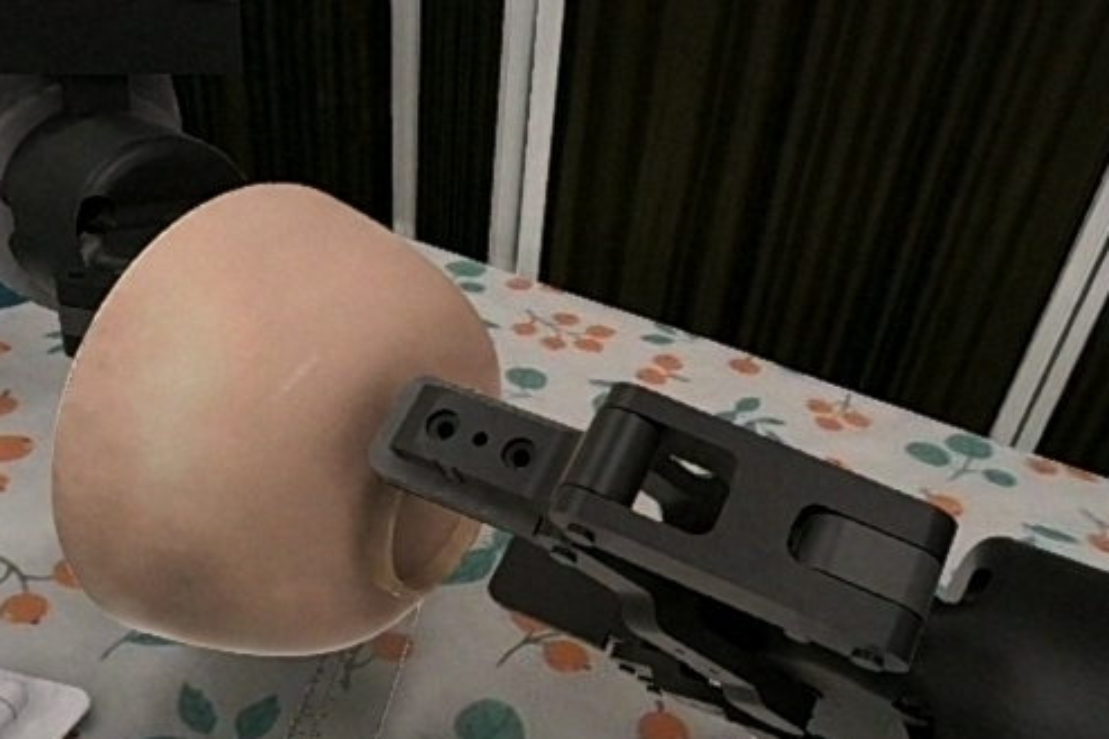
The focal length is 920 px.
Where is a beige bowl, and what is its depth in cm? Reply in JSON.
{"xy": [167, 459], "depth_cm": 18.1}
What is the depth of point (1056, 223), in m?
0.877
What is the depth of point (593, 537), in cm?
14.4
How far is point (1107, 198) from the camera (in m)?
0.844
